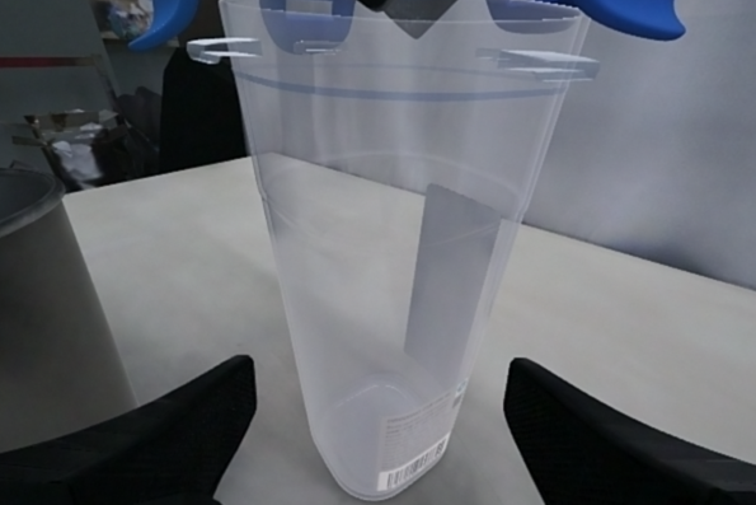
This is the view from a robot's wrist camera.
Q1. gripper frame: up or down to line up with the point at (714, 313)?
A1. Down

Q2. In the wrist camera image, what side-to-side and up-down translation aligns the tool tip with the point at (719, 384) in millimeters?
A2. Right: 200 mm / down: 51 mm

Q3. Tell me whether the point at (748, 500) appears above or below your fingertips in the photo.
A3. Below

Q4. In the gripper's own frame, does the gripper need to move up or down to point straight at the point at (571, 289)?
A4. Down

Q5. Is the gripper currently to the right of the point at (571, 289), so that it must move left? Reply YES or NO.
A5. NO

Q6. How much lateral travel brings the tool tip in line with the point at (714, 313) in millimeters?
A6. Right: 251 mm

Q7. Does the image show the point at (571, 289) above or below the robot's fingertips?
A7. Above

